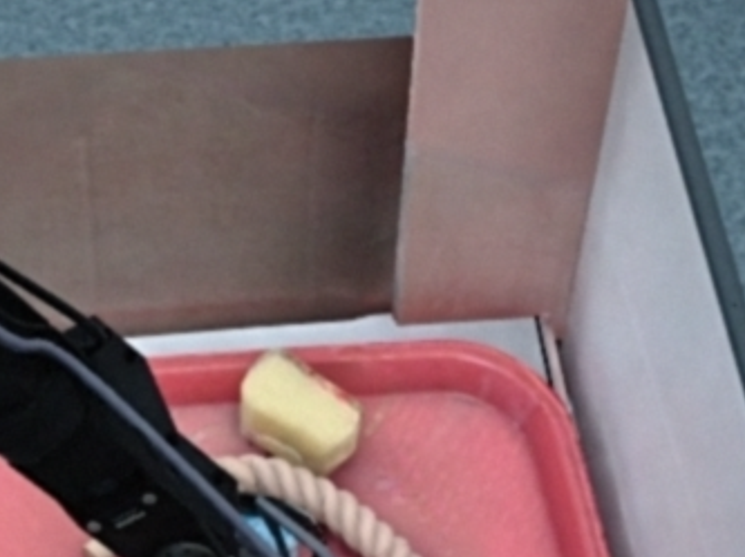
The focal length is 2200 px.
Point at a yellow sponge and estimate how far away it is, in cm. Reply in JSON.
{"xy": [300, 423], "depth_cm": 94.0}
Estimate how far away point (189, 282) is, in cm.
102.1
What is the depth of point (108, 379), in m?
0.674
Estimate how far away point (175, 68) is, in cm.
92.1
